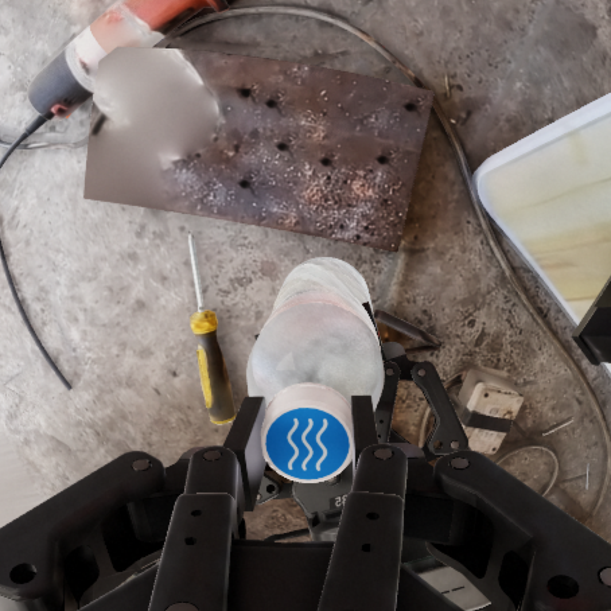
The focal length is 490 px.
In this image, the depth of the yellow handled screwdriver at pixel (209, 347) is roughly 49.0 cm.
The distance from the camera to the dark brown block at pixel (269, 116) is 40.2 cm.
The estimated depth of the spot at (568, 308) from the camera is 46.3 cm.
The Euclidean distance from the dark brown block at pixel (269, 116) to the yellow handled screwdriver at pixel (209, 347) measures 23.4 cm.
The spot at (294, 186) sits 41.5 cm from the camera.
The z-distance from the camera to the spot at (573, 167) is 31.7 cm.
Of the spot at (403, 376) and the spot at (343, 583), the more remote from the camera is the spot at (403, 376).
